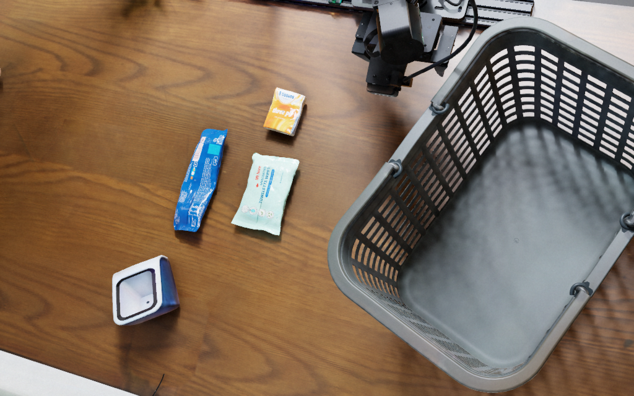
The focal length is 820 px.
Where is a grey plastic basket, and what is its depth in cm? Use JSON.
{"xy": [487, 331], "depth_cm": 121.2}
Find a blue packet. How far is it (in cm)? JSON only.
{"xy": [212, 148], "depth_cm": 142.2}
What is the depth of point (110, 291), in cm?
143.5
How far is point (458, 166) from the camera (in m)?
1.222
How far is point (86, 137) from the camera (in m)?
1.541
